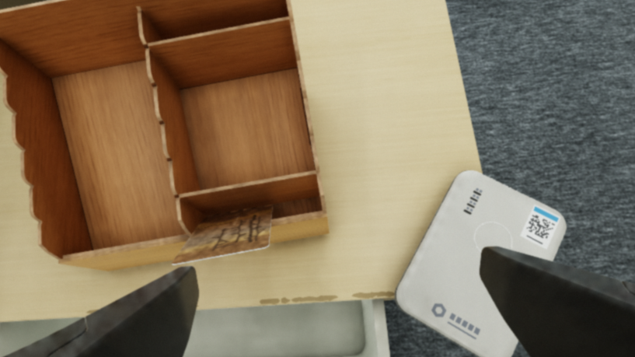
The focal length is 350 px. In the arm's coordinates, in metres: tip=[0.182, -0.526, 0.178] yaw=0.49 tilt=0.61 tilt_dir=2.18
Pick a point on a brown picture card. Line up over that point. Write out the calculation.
Brown picture card: pixel (230, 226)
Where the gripper would land: (339, 293)
Error right in the image: about -0.069 m
Error up in the image: about 0.047 m
Image right, in the arm's axes = (cos(yaw), sin(yaw)) = (cos(0.49), sin(0.49)) = (0.882, 0.471)
Image up, in the arm's axes = (-sin(yaw), cos(yaw)) = (-0.471, 0.882)
Move = error right * image right + error up * image up = -0.069 * (0.882, 0.471) + 0.047 * (-0.471, 0.882) = (-0.083, 0.009) m
Target = tip + move = (0.182, -0.526) + (-0.083, 0.009) = (0.099, -0.517) m
Length of the move = sqrt((-0.083)^2 + 0.009^2) = 0.083 m
Lined up to begin with (within 0.02 m)? 0.083 >= 0.02, so no
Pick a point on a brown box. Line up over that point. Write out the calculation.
Brown box: pixel (221, 82)
Where the gripper would land: (339, 293)
Error right in the image: about -0.074 m
Error up in the image: about 0.156 m
Image right, in the arm's axes = (cos(yaw), sin(yaw)) = (cos(0.49), sin(0.49)) = (0.882, 0.471)
Image up, in the arm's axes = (-sin(yaw), cos(yaw)) = (-0.471, 0.882)
Move = error right * image right + error up * image up = -0.074 * (0.882, 0.471) + 0.156 * (-0.471, 0.882) = (-0.139, 0.103) m
Target = tip + move = (0.182, -0.526) + (-0.139, 0.103) = (0.043, -0.423) m
Length of the move = sqrt((-0.139)^2 + 0.103^2) = 0.173 m
Lined up to begin with (within 0.02 m)? 0.173 >= 0.02, so no
